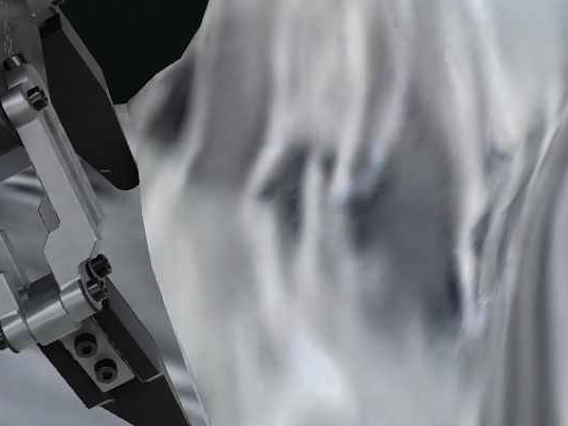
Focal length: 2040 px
1. Can you tell how far the spot at <143, 95> is from the camera? [millimeters]
606
2. Can you tell how far the spot at <344, 13> is from the camera? [millimeters]
573
3. Can you tell how far the spot at <124, 327> is from the camera? [millimeters]
479
4. Can you tell how far the spot at <424, 279> is from the camera? [millimeters]
501
5. Can you tell how far the spot at <65, 301> is from the camera? [millimeters]
458
6. Can you tell how far the spot at <432, 239> is from the camera? [millimeters]
508
7. What's the z-distance of the spot at <315, 192> from the camera? [millimeters]
541
8. Report the point-to-point distance between the spot at <424, 279> and the spot at <65, 301>. [millimeters]
94
